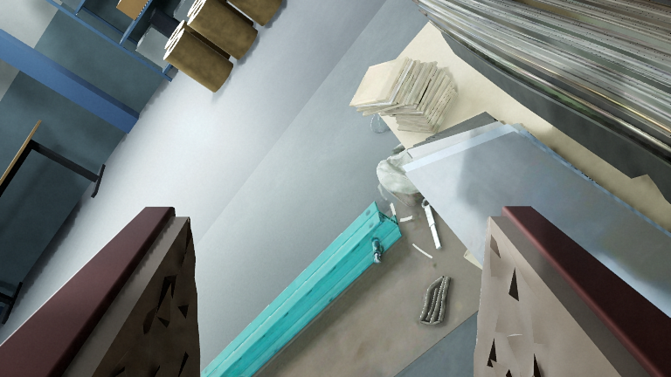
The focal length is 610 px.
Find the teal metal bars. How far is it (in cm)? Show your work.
Location: (335, 283)
Edges: (295, 292), (316, 314)
Span in pixels = √((316 − 295)² + (314 − 292)²) = 30 px
Physical span ≈ 8.5 cm
Depth = focal length × physical span / span in pixels = 610 × 8.5 / 30 = 172.8 cm
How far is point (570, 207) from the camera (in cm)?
32.8
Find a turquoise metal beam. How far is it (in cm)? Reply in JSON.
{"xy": [280, 300], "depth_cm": 165.9}
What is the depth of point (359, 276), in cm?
155.9
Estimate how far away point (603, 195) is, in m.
0.315
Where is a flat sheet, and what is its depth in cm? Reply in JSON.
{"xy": [446, 152], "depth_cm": 45.2}
